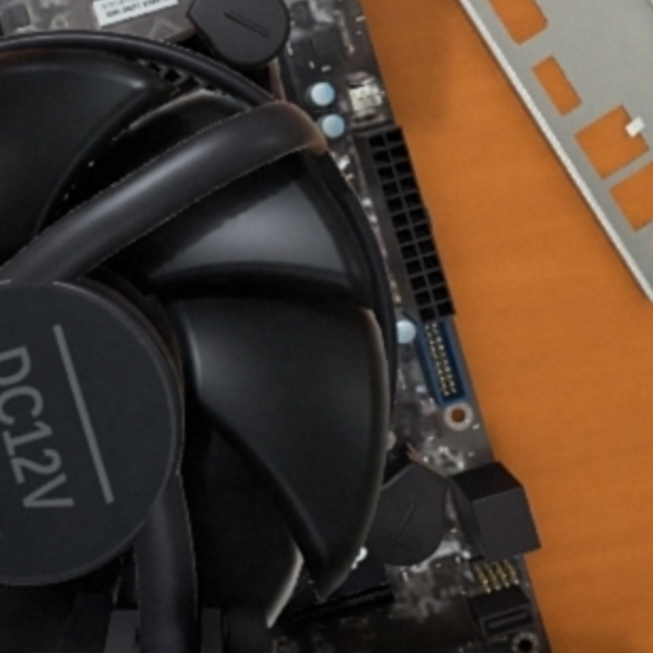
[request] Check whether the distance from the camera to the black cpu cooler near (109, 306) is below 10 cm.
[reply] Yes
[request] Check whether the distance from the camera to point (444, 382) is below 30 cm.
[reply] Yes
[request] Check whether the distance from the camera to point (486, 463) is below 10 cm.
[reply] No
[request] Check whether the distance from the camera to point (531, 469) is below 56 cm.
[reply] Yes
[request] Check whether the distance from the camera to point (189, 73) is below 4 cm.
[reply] No
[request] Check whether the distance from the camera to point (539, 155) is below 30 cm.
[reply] Yes
